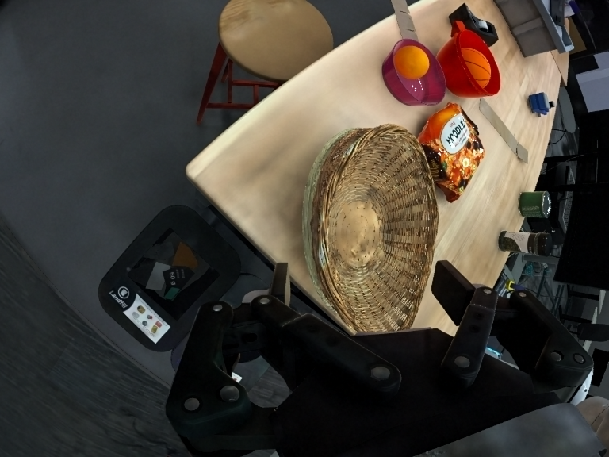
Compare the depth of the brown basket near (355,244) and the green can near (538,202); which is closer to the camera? The brown basket.
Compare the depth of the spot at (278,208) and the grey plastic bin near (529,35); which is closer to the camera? The spot at (278,208).
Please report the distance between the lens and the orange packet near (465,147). About 0.414 m.
